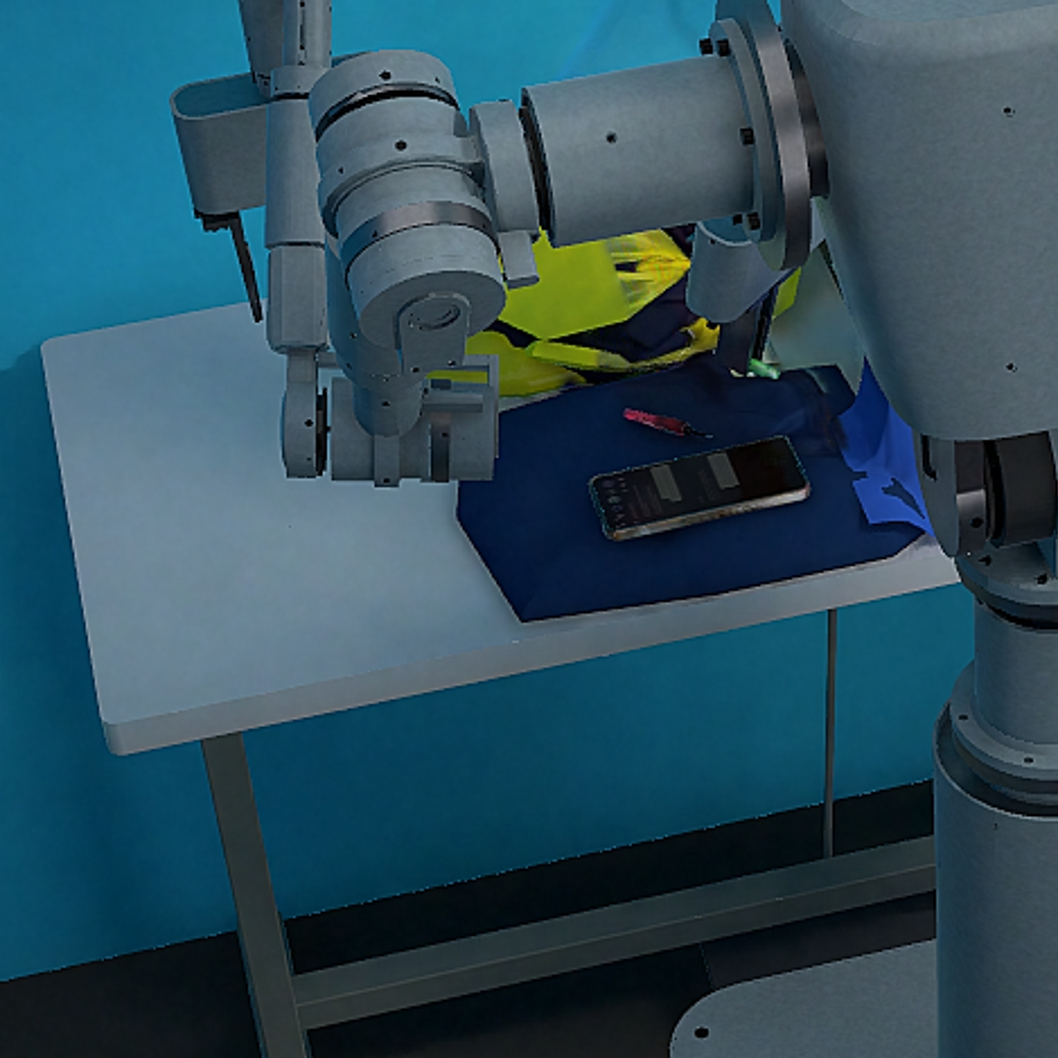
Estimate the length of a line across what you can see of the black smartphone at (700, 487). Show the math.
Physical size ≈ 16.4 cm
Edge pixels: (595, 511), (800, 465)
Apparent size = √((800 - 595)² + (511 - 465)²) = 210 px
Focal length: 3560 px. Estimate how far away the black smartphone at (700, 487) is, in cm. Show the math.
Distance = focal length · physical size / apparent size = 3560 · 16.4 / 210 = 278.0 cm
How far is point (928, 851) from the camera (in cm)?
334.4
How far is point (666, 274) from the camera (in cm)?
290.0
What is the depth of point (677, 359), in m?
2.921
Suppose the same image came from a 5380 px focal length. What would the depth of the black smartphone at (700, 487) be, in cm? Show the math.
Distance = focal length · physical size / apparent size = 5380 · 16.4 / 210 = 420.2 cm
